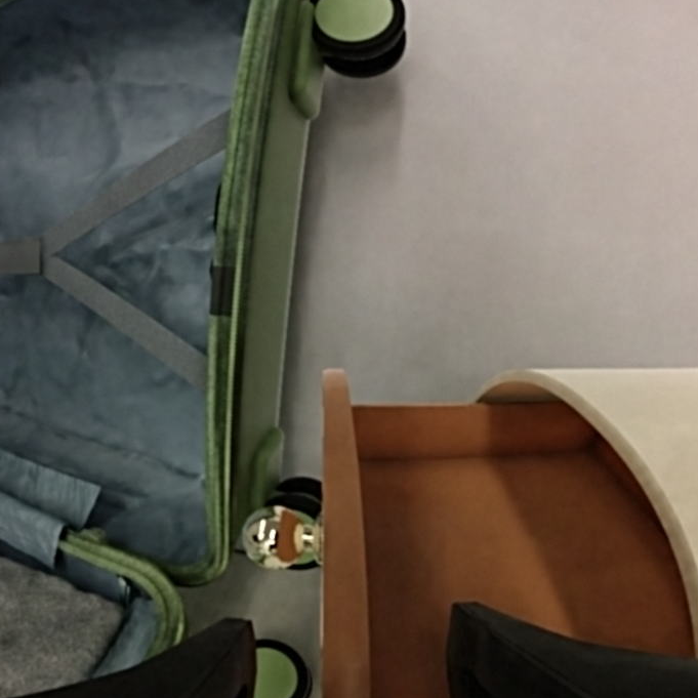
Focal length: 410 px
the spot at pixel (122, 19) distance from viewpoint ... 215 millimeters.
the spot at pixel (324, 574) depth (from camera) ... 60 millimeters.
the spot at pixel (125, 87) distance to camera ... 246 millimeters.
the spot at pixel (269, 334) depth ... 235 millimeters.
